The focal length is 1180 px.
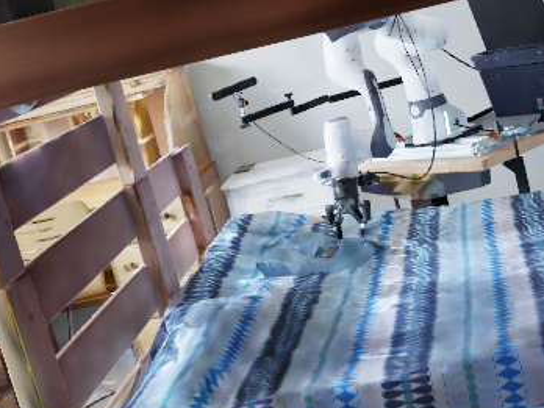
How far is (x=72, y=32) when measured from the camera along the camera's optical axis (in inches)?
81.15

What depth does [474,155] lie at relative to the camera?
3.638m

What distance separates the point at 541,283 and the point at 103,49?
1129 millimetres

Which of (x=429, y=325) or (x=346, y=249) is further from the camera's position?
(x=346, y=249)

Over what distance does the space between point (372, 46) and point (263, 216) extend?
4.970 feet

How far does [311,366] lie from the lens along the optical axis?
2.416 metres

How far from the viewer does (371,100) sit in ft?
11.182

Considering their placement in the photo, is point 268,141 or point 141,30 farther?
point 268,141

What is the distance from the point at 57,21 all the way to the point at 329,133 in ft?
4.668

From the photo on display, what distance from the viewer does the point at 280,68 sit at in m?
4.910

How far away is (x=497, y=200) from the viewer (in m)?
3.508

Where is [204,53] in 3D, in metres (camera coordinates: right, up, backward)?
(-0.115, 0.256, -2.035)

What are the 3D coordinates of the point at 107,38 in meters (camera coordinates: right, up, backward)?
(-0.282, 0.284, -2.055)

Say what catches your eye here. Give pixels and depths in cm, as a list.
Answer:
- patterned duvet (225,344): 251.2 cm

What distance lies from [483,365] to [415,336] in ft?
0.980

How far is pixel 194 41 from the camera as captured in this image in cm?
203.3

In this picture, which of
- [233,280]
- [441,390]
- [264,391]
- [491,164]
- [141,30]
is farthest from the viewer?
[491,164]

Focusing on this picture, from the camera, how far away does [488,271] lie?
2832 mm
